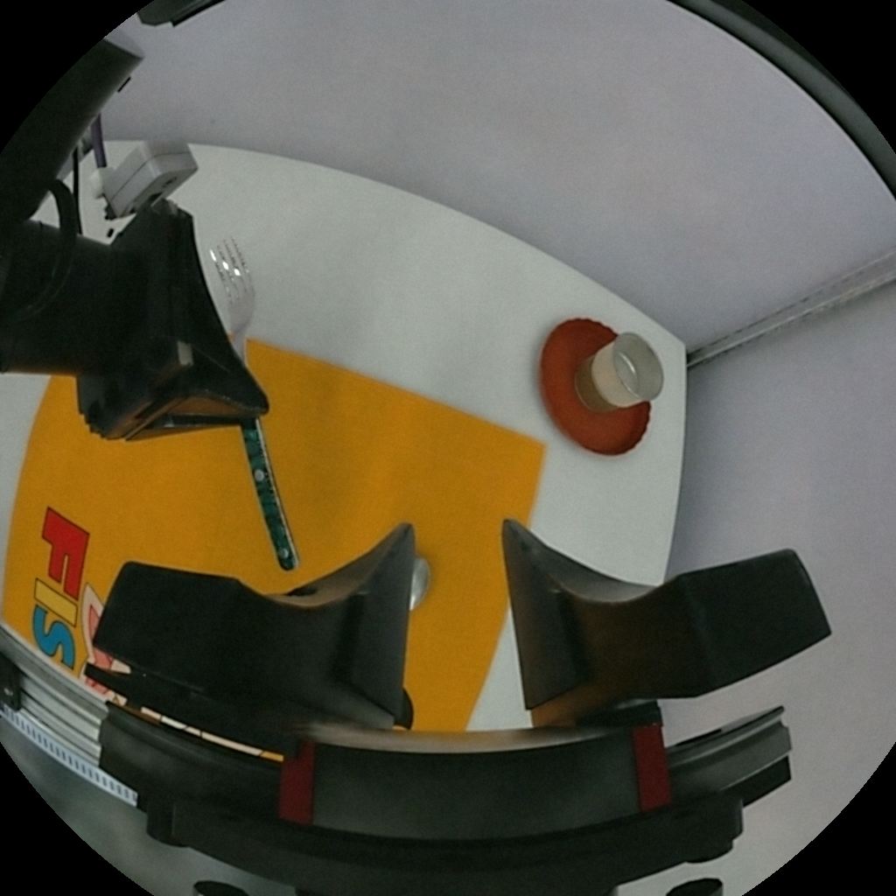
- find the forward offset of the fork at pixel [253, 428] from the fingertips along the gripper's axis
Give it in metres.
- The fork at pixel [253, 428] is 0.063 metres ahead.
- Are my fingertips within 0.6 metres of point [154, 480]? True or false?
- True
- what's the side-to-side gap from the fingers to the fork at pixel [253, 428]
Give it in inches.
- 4.5 inches left to line up with the fork at pixel [253, 428].
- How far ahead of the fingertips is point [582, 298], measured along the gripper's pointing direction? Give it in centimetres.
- 38.9 centimetres in the pointing direction.
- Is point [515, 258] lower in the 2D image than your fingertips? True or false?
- False.
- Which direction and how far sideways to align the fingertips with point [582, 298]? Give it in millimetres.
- 183 millimetres right, approximately.
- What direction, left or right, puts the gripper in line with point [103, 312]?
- Left.
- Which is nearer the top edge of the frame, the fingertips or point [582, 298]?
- Point [582, 298] is nearer the top of the frame than the fingertips.
